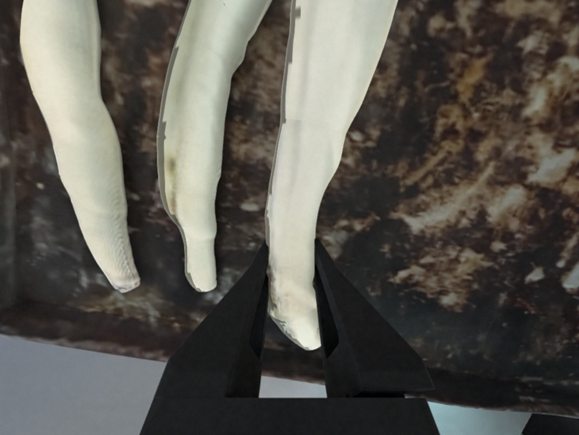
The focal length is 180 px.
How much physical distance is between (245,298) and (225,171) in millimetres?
113

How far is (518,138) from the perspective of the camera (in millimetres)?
150

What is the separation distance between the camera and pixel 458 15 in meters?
0.132

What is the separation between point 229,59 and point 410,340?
28.7 cm

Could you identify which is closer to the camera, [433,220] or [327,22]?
[327,22]

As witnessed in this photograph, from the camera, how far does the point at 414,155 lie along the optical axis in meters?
0.153

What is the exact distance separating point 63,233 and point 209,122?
0.165m

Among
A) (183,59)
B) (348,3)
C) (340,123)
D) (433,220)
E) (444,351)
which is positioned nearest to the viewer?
(348,3)

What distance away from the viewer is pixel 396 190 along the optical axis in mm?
158

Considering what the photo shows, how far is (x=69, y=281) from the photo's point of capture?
16.3 cm

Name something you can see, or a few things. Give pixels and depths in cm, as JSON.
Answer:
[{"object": "white dough rope", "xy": [59, 26], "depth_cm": 10.6}]

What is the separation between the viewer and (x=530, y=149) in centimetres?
15.2

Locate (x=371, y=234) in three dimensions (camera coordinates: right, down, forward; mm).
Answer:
(75, 15, 165)

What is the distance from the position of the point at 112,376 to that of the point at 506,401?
46.1 cm

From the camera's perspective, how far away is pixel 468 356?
0.185m

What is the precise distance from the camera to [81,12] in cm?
10.9

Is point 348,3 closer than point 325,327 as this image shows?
Yes

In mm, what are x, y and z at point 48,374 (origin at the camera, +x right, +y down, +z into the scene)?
(-323, 209, 243)
